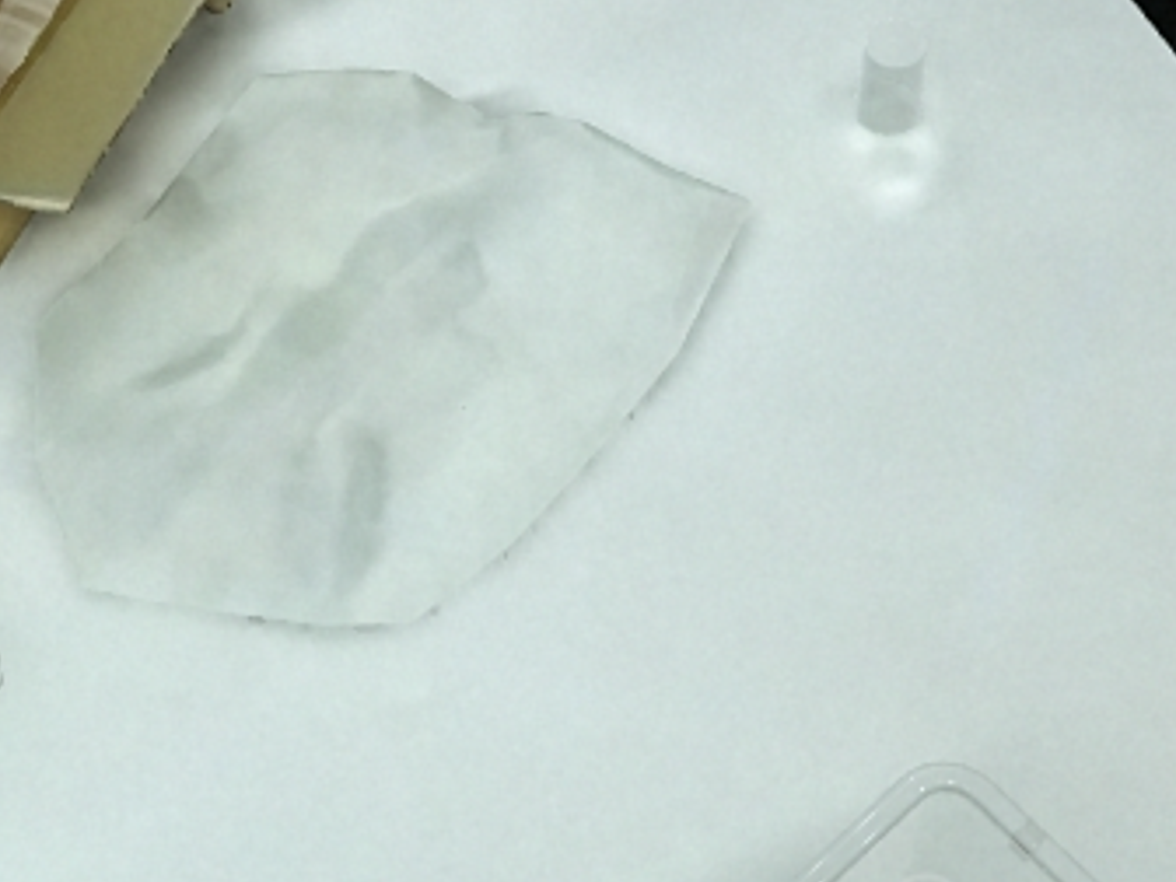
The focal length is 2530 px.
Does the crumpled sheet @ x=474, y=260 measure less than 53 cm from side to side? Reply YES or NO. YES
If I'm looking through this camera, how far away is the crumpled sheet @ x=474, y=260? About 86.8 cm.
